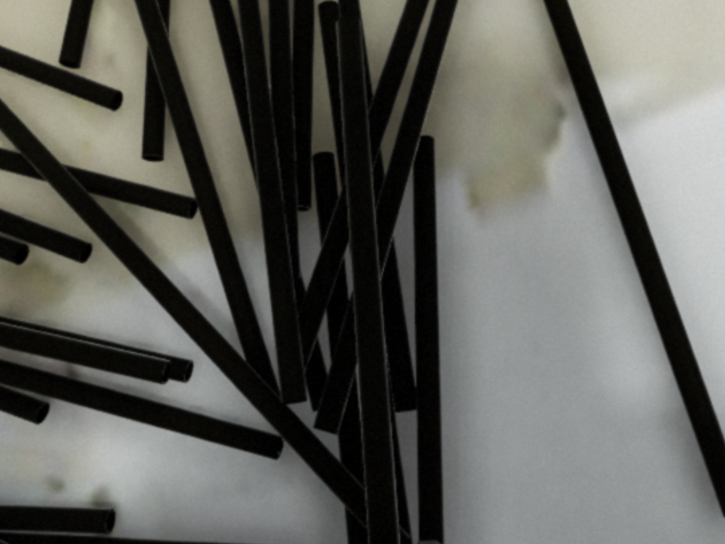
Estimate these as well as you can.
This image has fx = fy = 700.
> Compute the norm of the vector from point (x=231, y=51) to point (x=427, y=507). Answer in cm.
about 9.1 cm
> Compute the norm of the vector from the black straw at (x=361, y=266) to point (x=708, y=396). Answer in cm.
about 6.3 cm
> Compute the norm of the vector from point (x=442, y=517) to point (x=317, y=446). Answer in cm.
about 2.3 cm
